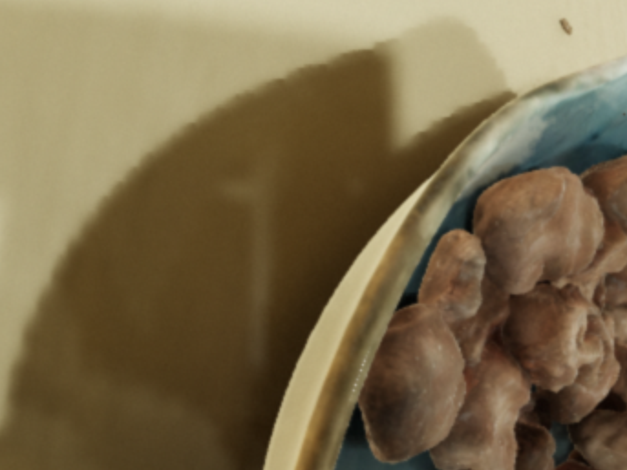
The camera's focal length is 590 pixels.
the surface at (81, 264) distance from lens: 9.0 cm
the surface at (353, 181) depth value: 12.5 cm
lens-to-surface at (172, 218) distance: 10.0 cm
3D distance between the surface at (278, 8) and the surface at (229, 222): 4.5 cm
the surface at (362, 75) depth value: 12.7 cm
the surface at (278, 8) depth (from camera): 11.3 cm
nearer of the surface at (52, 139) and the surface at (229, 222): The surface at (52, 139)
